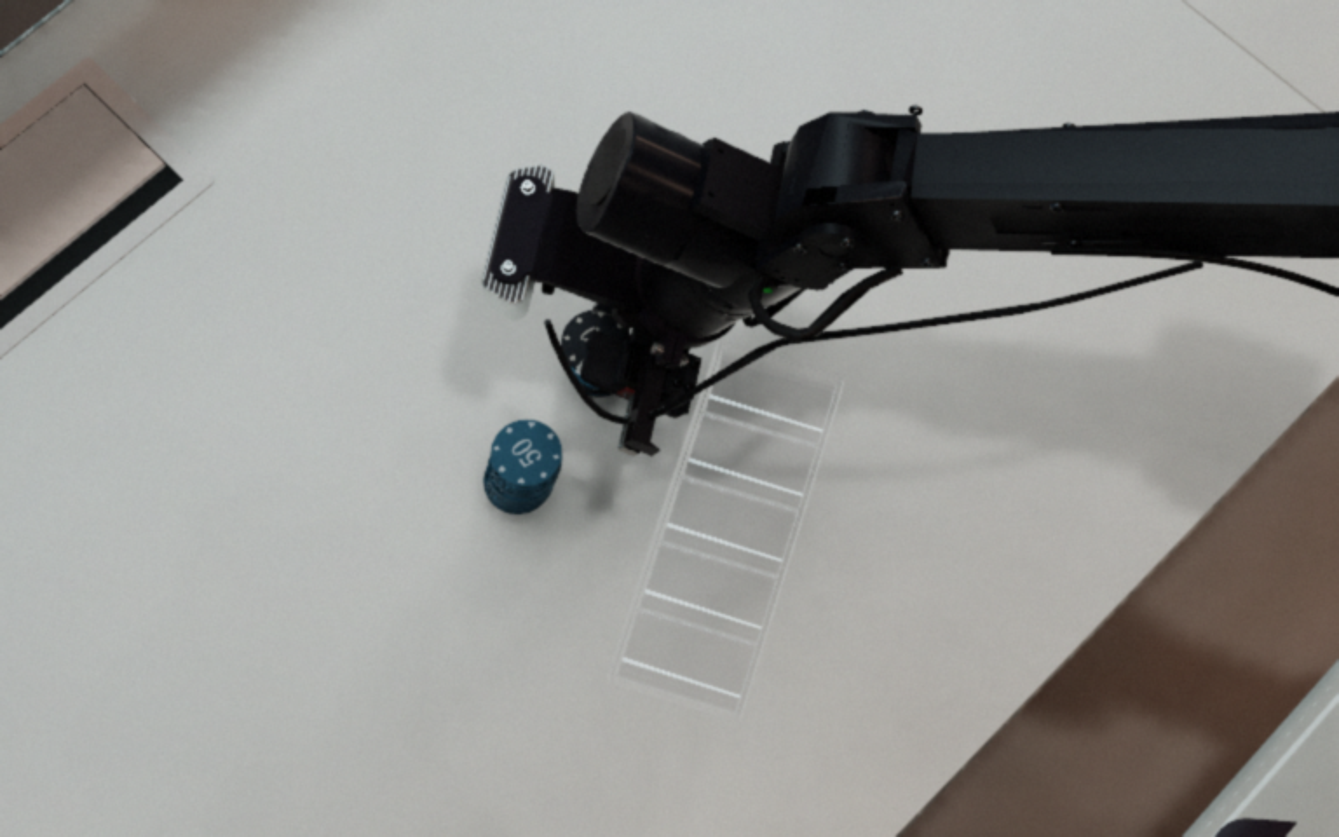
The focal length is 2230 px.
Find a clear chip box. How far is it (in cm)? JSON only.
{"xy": [708, 501], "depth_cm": 123.6}
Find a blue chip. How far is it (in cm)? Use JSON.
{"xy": [515, 461], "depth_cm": 119.8}
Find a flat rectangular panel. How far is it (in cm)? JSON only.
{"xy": [75, 157], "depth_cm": 132.0}
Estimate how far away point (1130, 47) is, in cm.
135.4
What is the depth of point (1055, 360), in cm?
127.8
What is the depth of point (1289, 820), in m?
1.181
